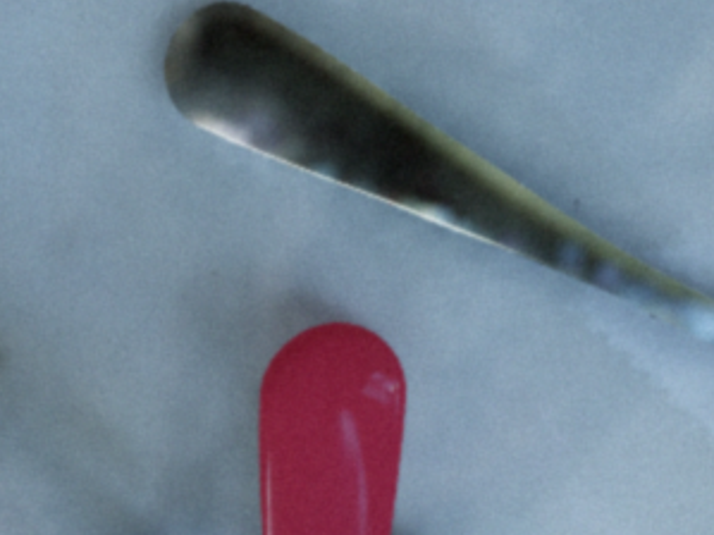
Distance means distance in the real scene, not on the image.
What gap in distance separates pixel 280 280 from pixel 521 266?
37mm

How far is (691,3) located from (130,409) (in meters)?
0.104

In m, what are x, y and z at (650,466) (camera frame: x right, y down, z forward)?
(0.047, 0.030, 0.111)

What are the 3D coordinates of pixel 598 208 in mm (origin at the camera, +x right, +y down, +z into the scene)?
(35, -10, 93)

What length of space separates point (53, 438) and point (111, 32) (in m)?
0.067

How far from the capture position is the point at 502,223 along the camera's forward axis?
0.083m

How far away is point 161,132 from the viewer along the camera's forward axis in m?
0.082

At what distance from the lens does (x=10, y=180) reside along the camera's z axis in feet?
0.269

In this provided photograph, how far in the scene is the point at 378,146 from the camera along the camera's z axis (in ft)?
0.261

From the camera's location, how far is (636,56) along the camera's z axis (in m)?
0.085

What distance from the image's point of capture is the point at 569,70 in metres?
0.085

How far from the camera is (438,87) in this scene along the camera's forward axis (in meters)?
0.083

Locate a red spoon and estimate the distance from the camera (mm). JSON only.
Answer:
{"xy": [325, 517], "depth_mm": 95}

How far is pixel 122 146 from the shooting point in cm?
8.2
